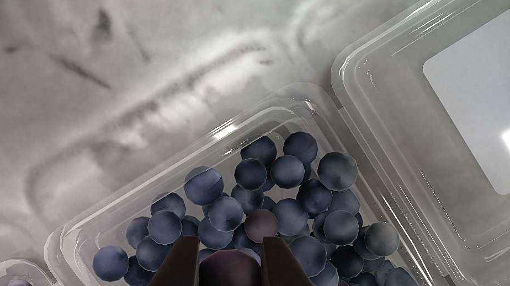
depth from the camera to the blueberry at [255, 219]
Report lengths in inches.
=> 9.9 in
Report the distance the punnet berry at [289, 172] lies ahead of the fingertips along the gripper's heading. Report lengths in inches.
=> 4.7 in
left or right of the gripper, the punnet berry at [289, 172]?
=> Right
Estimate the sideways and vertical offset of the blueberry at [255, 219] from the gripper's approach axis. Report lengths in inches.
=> Right 0.4 in / down 3.5 in
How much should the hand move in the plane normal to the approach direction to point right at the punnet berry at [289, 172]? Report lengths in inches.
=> Right 0.8 in / down 2.8 in
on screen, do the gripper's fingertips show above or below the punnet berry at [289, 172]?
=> Below
